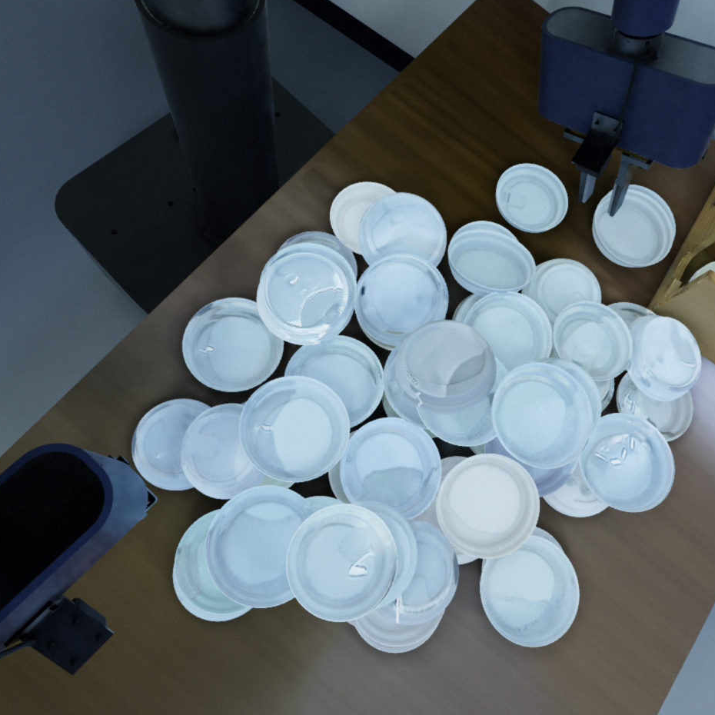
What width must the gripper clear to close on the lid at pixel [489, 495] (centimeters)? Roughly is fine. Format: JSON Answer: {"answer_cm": 9}
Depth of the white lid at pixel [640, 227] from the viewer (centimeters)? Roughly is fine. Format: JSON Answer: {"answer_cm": 65}
